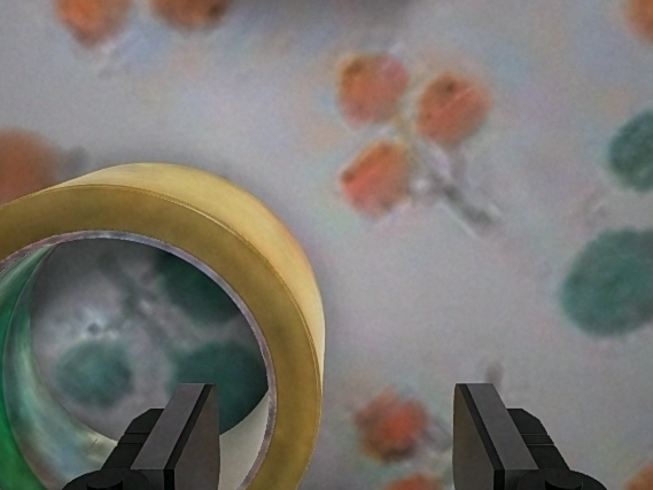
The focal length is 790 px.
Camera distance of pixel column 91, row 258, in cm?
I'd estimate 23.8 cm.
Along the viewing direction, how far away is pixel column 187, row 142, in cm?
Roughly 23.0 cm from the viewpoint.
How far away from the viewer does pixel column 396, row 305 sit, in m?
That's 0.239 m.
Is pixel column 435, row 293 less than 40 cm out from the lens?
yep
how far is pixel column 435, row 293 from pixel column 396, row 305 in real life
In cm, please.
Best guess: 1.2 cm.
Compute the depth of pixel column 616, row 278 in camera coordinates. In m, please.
Approximately 0.236 m.
